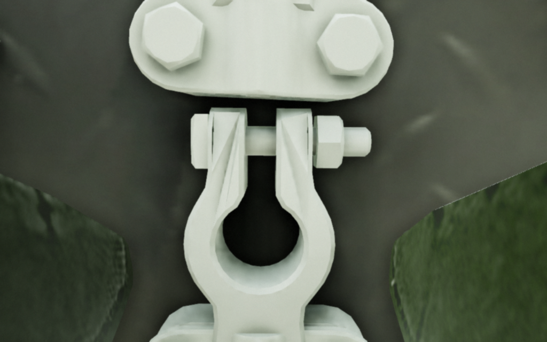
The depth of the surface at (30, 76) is 3.7 inches.
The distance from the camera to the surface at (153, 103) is 3.7 inches.
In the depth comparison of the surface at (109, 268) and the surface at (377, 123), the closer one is the surface at (109, 268).
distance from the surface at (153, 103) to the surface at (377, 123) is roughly 1.9 inches
